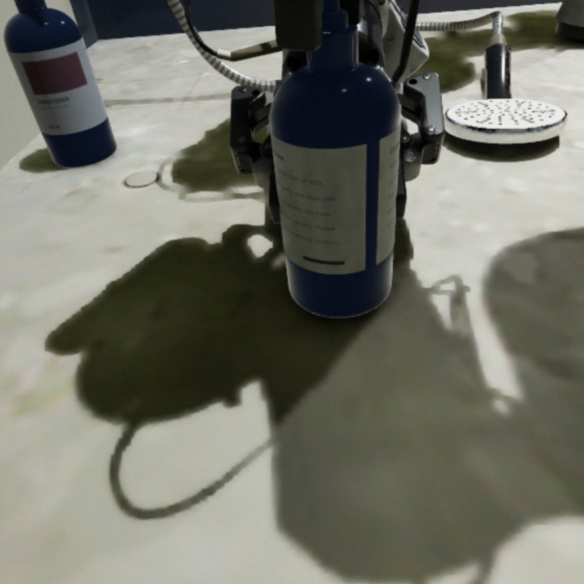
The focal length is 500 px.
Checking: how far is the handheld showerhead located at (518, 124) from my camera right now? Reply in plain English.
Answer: It's about 45.8 cm away.
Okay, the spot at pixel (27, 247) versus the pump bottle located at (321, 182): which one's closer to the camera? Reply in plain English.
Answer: That's the pump bottle located at (321, 182).
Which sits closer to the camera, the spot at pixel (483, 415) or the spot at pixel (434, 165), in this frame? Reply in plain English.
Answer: The closer one is the spot at pixel (483, 415).
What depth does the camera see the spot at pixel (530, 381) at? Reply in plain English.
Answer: Estimated at 27.5 cm.
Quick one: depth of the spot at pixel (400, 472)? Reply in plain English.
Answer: Roughly 24.1 cm from the viewpoint.
